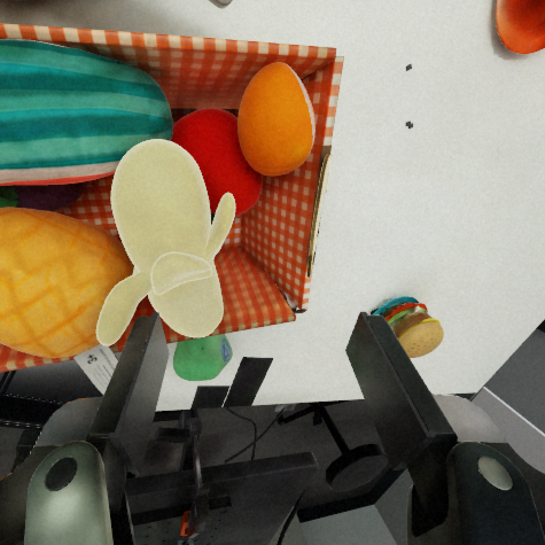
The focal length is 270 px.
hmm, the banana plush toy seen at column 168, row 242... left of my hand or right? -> left
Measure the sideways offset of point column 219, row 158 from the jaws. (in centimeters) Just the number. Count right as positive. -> -1.9
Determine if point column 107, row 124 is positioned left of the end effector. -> yep
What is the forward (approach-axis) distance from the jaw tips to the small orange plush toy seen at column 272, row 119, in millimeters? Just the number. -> 84
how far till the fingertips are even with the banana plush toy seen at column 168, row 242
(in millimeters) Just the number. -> 52
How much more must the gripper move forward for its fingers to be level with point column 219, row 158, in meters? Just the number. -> 0.104
